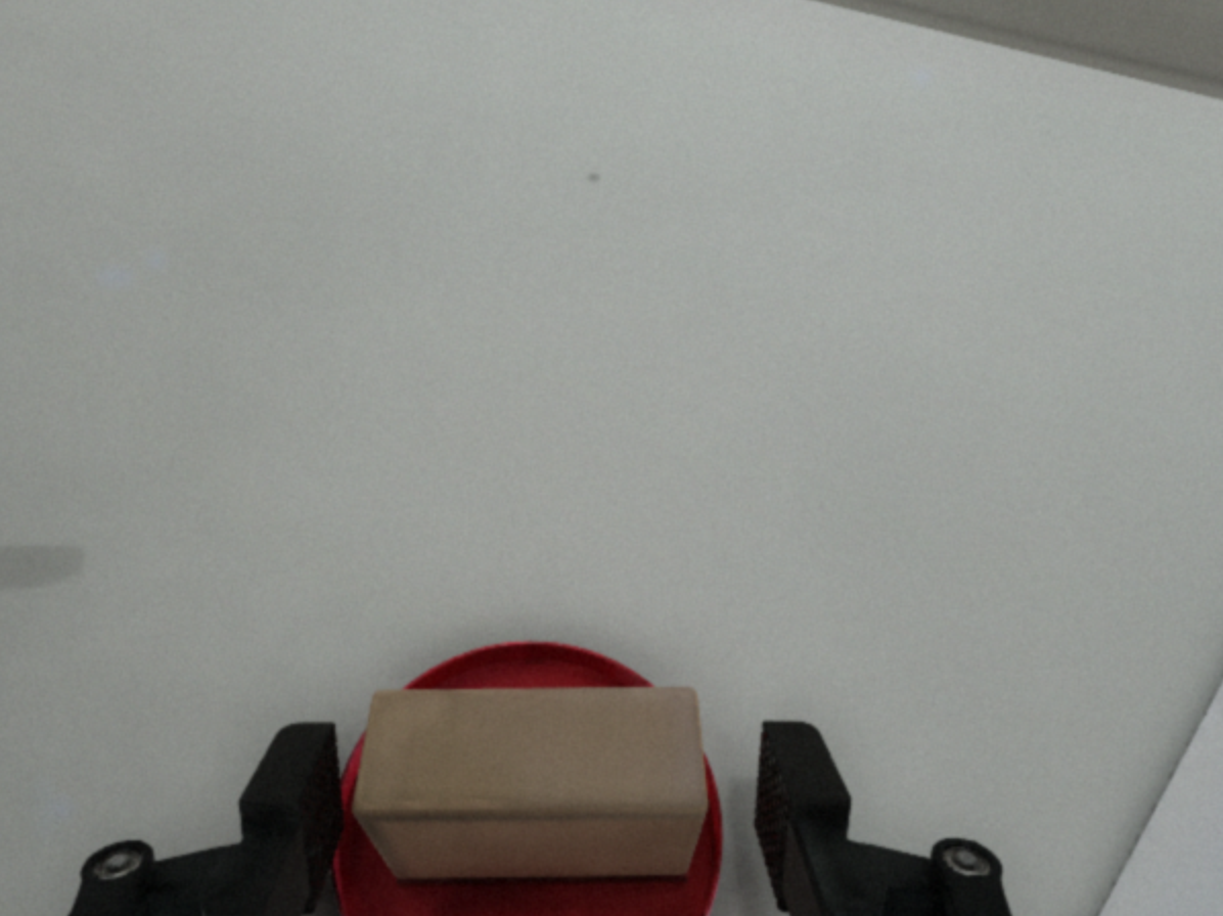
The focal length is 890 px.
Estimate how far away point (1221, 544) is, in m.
0.188
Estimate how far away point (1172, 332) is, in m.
0.228
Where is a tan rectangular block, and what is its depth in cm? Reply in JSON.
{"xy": [545, 798], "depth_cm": 11.2}
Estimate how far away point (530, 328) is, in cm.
22.7
